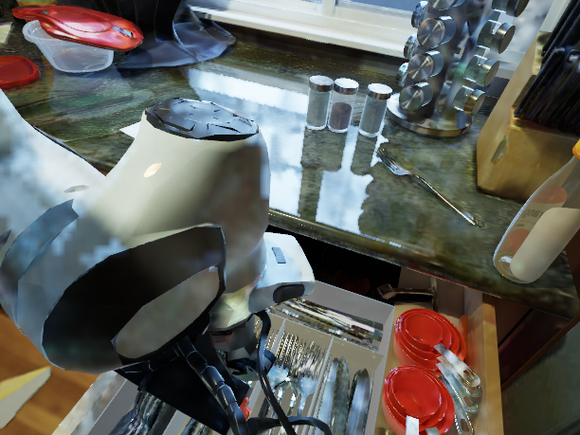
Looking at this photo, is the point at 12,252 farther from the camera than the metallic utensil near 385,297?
no
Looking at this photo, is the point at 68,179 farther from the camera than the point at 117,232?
yes
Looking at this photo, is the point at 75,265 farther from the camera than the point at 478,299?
no
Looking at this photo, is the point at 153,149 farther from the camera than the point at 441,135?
no
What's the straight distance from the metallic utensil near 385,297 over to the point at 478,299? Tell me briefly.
Roughly 13.9 cm.
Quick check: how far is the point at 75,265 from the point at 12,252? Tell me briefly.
Around 4.0 cm.
